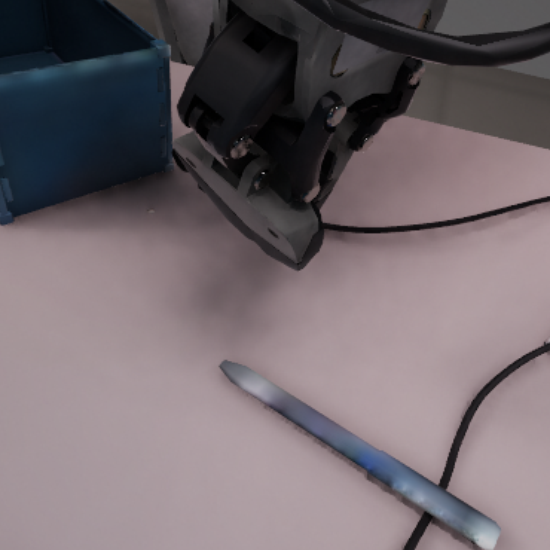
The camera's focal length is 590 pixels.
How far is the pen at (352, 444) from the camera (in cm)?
25.1
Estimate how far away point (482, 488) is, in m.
0.258
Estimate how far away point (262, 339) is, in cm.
30.3
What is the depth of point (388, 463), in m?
0.249
